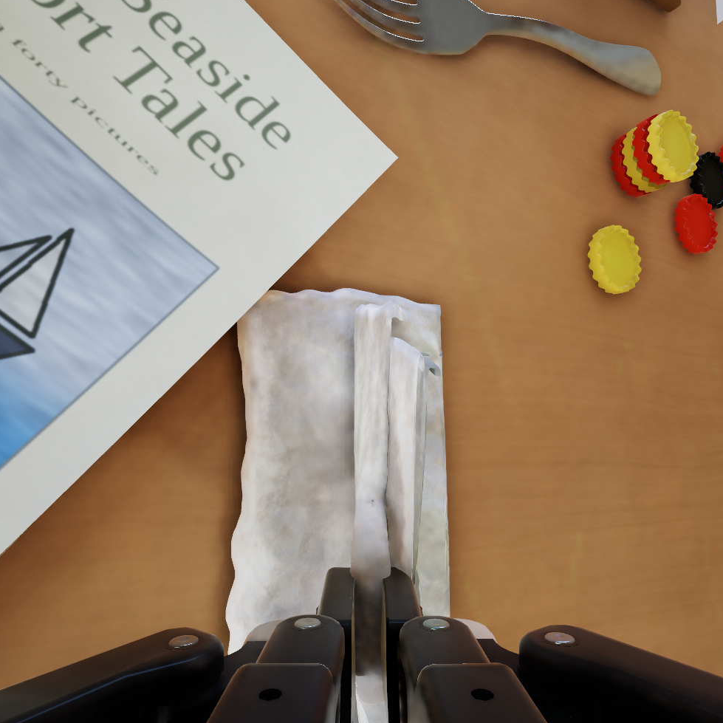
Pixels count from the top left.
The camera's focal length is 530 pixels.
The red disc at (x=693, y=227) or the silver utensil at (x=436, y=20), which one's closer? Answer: The silver utensil sits closer.
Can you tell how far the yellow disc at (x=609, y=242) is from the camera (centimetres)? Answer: 25.1 centimeters, roughly.
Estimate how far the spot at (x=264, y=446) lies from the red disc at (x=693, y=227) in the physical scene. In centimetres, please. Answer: Straight line: 26.6 centimeters.
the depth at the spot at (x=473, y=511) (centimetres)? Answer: 20.4 centimeters.
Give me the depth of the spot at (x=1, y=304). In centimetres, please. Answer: Around 10.2 centimeters.
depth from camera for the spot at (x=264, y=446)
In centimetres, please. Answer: Estimated at 15.7 centimeters.
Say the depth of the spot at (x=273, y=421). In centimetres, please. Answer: 15.9 centimeters, roughly.
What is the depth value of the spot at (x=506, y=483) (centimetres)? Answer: Its depth is about 21.3 centimeters.
